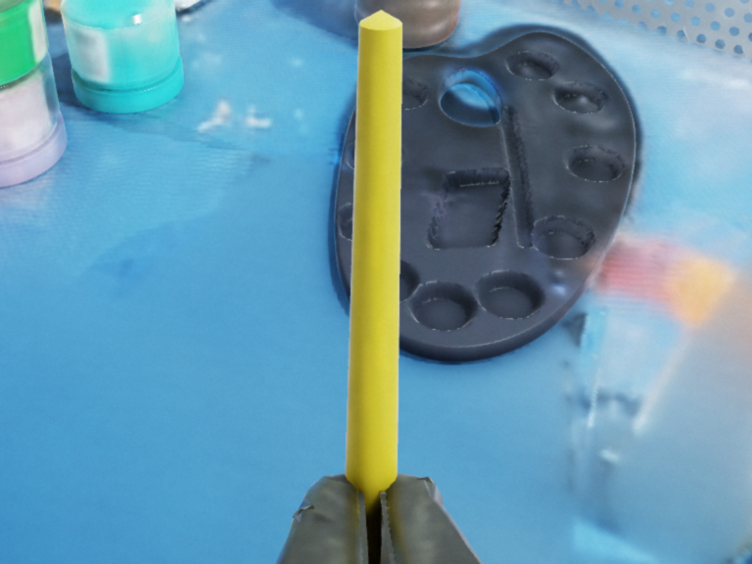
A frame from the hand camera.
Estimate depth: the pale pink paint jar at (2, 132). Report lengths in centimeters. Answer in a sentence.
The distance from the camera to the pale pink paint jar at (2, 132) is 48.5 centimetres.
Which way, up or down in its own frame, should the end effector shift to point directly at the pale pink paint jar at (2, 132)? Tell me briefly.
Move down.
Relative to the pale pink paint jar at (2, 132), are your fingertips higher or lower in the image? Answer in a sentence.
In the image, the fingertips appear lower than the pale pink paint jar at (2, 132).
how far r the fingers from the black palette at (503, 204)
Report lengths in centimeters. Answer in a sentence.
The separation between the fingertips and the black palette at (503, 204) measures 39.5 centimetres.
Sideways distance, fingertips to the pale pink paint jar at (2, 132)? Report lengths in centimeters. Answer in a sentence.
Measured left/right from the fingertips, the pale pink paint jar at (2, 132) sits 15.7 centimetres left.
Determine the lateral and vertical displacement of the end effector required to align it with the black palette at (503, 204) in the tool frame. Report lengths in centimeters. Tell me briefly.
Go 7.8 centimetres right and 14.6 centimetres down.
